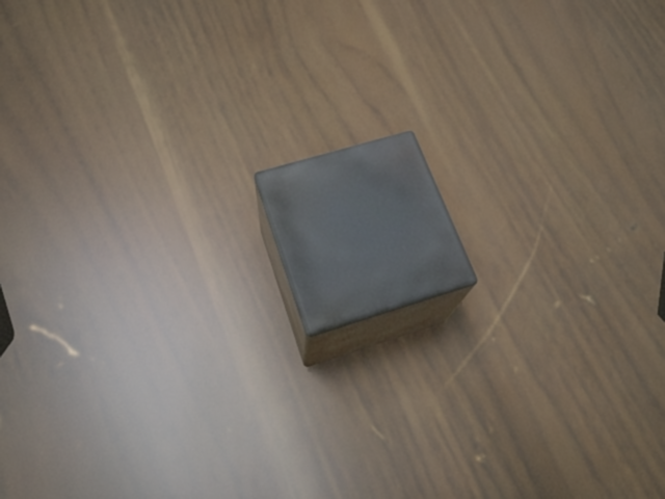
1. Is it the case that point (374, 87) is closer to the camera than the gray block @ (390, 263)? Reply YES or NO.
NO
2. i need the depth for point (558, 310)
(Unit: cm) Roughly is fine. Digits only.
25
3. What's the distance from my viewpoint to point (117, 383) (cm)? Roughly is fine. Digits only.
23
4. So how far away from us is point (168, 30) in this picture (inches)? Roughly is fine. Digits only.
11
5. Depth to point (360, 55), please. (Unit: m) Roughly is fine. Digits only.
0.28
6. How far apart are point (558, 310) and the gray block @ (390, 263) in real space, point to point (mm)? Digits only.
85
